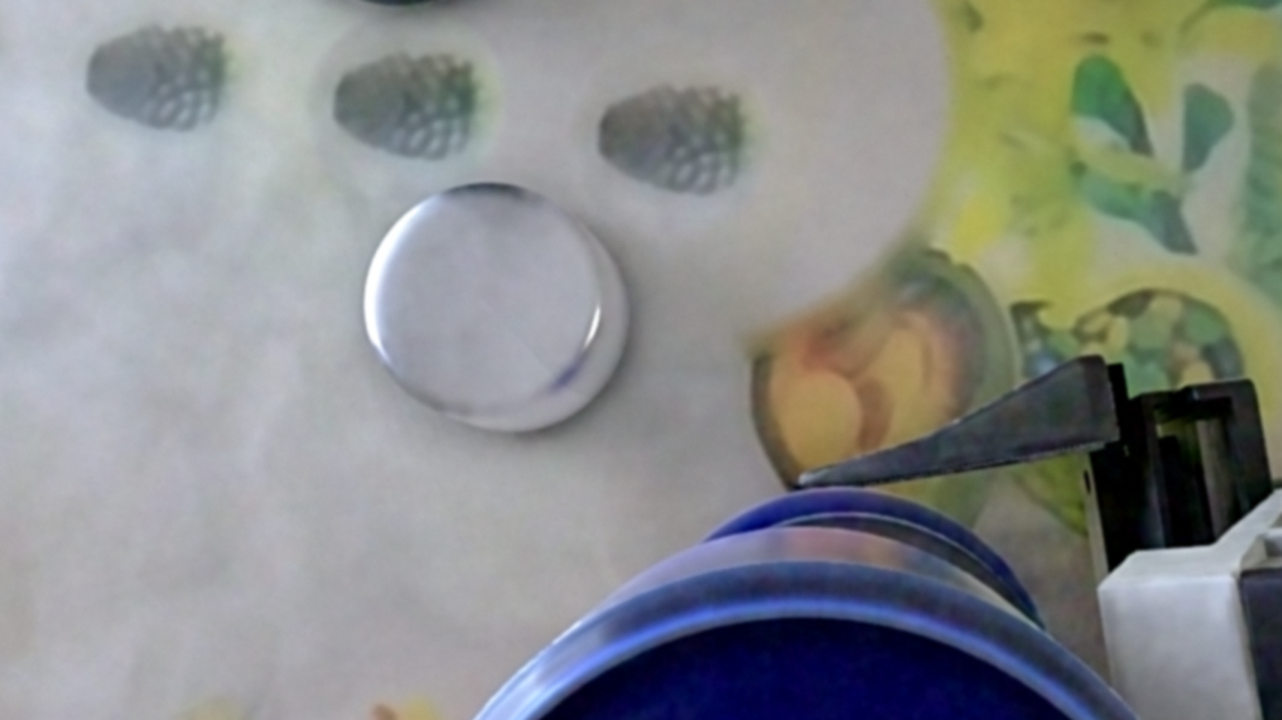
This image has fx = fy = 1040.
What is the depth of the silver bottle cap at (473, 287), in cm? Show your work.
Real span: about 7.4 cm
Endpoints: (403, 217), (588, 402)
Apparent span = sqrt((588 - 403)^2 + (402 - 217)^2) = 262 px
Distance from the camera = focal length * real span / apparent span = 1040 * 7.4 / 262 = 29.4 cm
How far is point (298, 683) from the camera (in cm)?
31.2
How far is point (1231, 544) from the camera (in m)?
0.17
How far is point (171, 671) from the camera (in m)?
0.31
